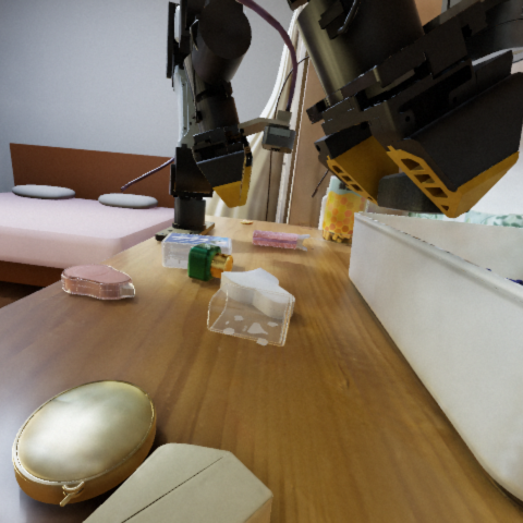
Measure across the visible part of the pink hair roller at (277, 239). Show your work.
True size ≈ 9.3 cm
Edge pixels: (252, 236), (302, 242)
Apparent size = √((302 − 252)² + (242 − 236)²) = 50 px
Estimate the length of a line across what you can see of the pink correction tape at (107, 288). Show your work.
True size ≈ 6.6 cm
Edge pixels: (62, 281), (132, 281)
Apparent size = 132 − 62 = 70 px
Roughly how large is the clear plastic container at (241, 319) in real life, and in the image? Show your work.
True size ≈ 6.2 cm
Edge pixels: (208, 306), (289, 322)
Apparent size = √((289 − 208)² + (322 − 306)²) = 83 px
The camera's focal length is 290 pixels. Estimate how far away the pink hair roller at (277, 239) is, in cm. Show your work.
Distance from the camera = focal length × true size ÷ apparent size = 290 × 9.3 ÷ 50 = 53.9 cm
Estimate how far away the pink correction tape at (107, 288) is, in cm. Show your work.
Distance from the camera = focal length × true size ÷ apparent size = 290 × 6.6 ÷ 70 = 27.3 cm
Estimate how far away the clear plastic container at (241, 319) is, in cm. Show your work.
Distance from the camera = focal length × true size ÷ apparent size = 290 × 6.2 ÷ 83 = 21.7 cm
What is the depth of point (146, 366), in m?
0.185
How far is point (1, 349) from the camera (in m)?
0.189
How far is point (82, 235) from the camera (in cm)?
164.4
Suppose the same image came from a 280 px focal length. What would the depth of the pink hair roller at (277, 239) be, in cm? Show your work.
Distance from the camera = focal length × true size ÷ apparent size = 280 × 9.3 ÷ 50 = 52.1 cm
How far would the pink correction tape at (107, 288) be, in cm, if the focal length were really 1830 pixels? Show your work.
Distance from the camera = focal length × true size ÷ apparent size = 1830 × 6.6 ÷ 70 = 172.5 cm
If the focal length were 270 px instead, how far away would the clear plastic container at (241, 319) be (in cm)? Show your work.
Distance from the camera = focal length × true size ÷ apparent size = 270 × 6.2 ÷ 83 = 20.2 cm
